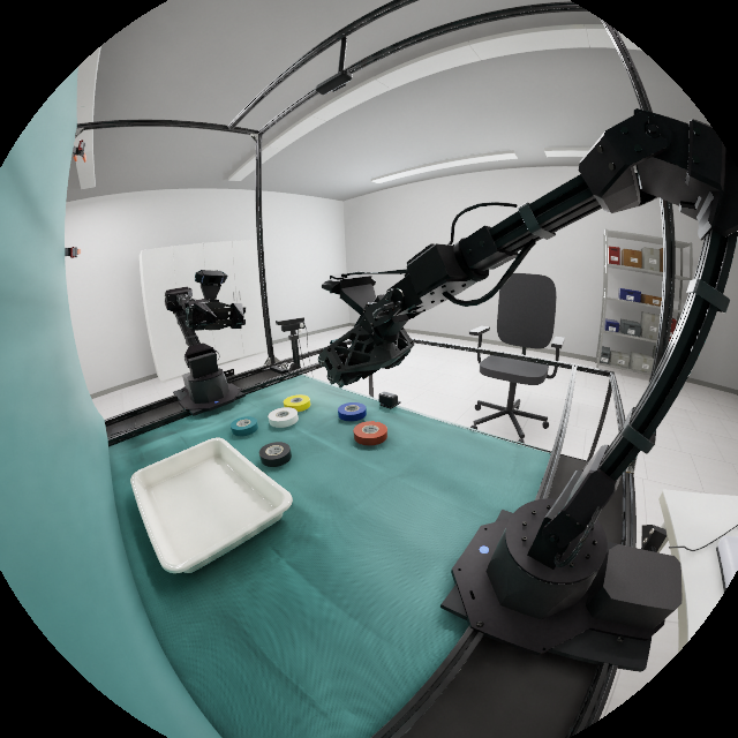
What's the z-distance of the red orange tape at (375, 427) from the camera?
63.9 centimeters.
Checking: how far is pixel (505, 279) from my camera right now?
23.0 centimeters.
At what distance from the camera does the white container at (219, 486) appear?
46.3 centimeters.
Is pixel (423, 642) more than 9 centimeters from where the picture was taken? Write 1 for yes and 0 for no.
1
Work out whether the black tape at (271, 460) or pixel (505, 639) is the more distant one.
The black tape at (271, 460).
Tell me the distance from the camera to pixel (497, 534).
32.0 centimeters.
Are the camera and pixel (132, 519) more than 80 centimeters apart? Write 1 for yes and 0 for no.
0
